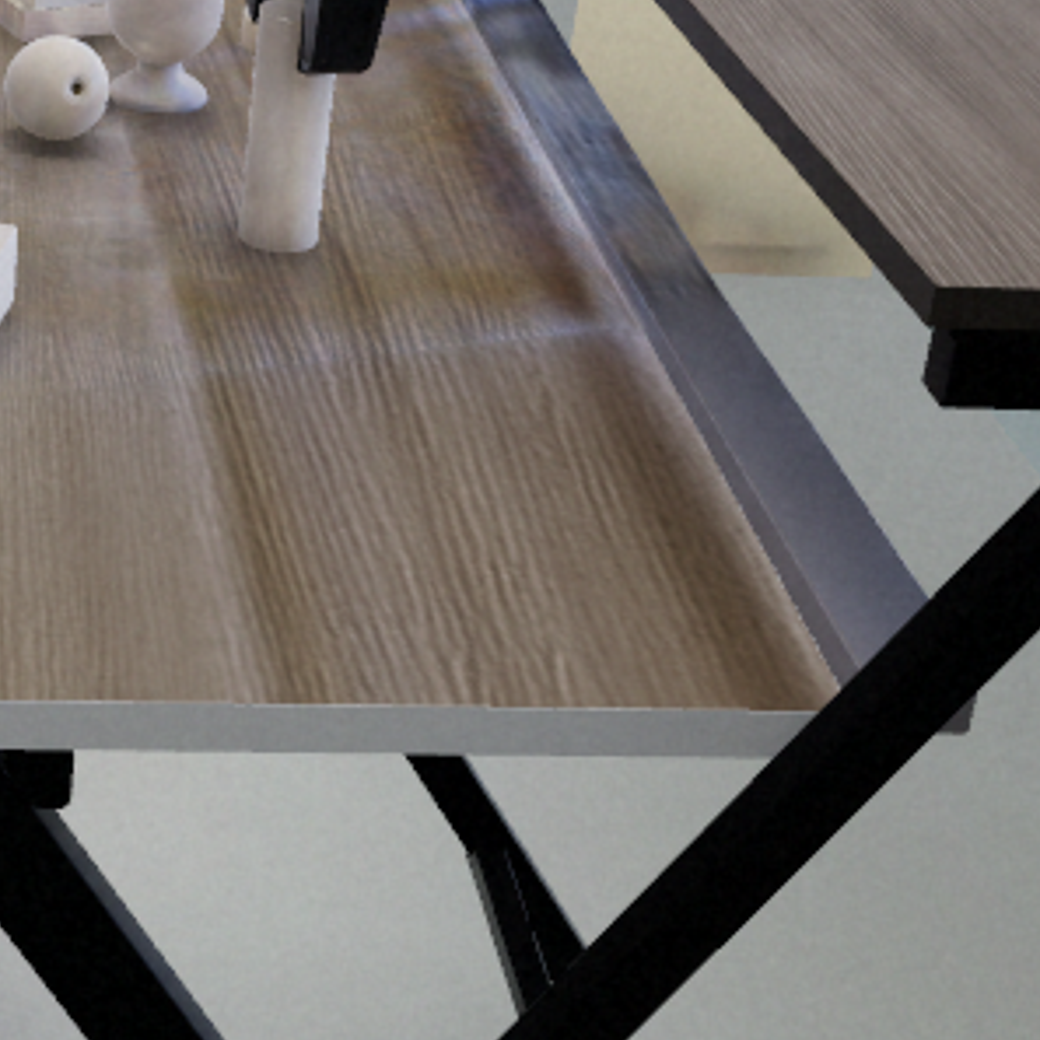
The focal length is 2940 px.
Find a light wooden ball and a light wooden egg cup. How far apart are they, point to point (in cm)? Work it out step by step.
Light wooden ball: pixel (64, 82), depth: about 117.1 cm
Light wooden egg cup: pixel (180, 22), depth: about 120.7 cm
Offset across the image: about 5.5 cm
Depth offset = 120.7 - 117.1 = 3.6 cm
Total distance = sqrt(offset across the image^2 + depth offset^2) = sqrt(5.5^2 + 3.6^2) = 6.6 cm
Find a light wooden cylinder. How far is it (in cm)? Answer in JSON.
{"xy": [278, 96], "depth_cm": 108.3}
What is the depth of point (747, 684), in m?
0.854
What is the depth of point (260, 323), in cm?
105.3
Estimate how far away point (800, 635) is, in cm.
88.1
